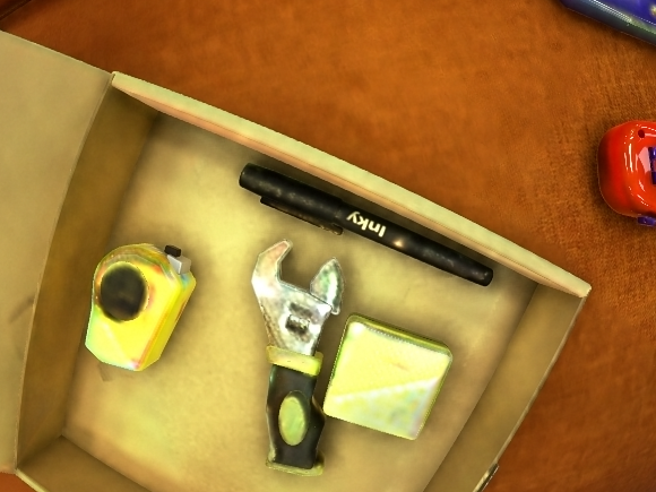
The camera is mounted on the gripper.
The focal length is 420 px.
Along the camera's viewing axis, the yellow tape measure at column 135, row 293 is 19.9 cm out.
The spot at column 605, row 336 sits 21.0 cm from the camera.
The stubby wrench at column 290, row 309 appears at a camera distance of 20.6 cm.
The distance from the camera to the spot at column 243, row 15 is 22.2 cm.
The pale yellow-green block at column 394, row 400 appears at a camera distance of 19.6 cm.
